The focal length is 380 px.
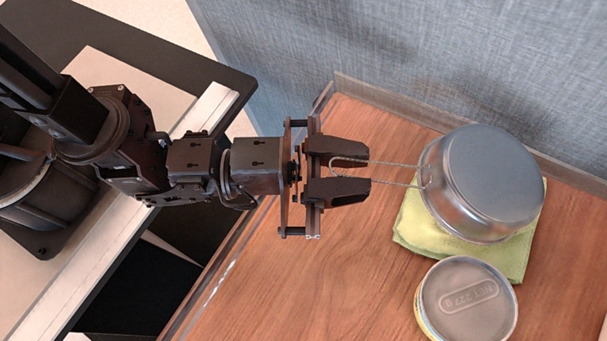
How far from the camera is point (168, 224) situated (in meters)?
0.958

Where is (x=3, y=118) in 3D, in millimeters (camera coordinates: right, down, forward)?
(-249, -44, 318)

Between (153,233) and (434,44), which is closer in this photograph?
(434,44)

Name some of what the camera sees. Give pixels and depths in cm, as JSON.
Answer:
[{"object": "saucepan", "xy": [509, 189], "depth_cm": 28.1}]

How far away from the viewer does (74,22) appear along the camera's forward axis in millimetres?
568

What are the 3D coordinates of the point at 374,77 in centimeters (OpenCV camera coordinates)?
(7.4, -9.6, 39.7)

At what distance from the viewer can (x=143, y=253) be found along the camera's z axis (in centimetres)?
65.4

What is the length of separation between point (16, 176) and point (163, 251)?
1.337ft

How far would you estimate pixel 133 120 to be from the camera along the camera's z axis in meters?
0.255

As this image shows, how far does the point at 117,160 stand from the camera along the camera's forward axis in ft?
0.837

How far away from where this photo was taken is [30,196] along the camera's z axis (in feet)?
1.082

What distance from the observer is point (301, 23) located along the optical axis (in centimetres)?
38.7

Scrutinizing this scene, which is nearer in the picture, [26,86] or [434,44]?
[26,86]

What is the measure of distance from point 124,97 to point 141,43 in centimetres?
32.0

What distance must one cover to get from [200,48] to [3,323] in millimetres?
1234

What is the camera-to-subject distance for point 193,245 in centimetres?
92.3

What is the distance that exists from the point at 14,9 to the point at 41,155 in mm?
439

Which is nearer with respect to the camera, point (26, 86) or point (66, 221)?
point (26, 86)
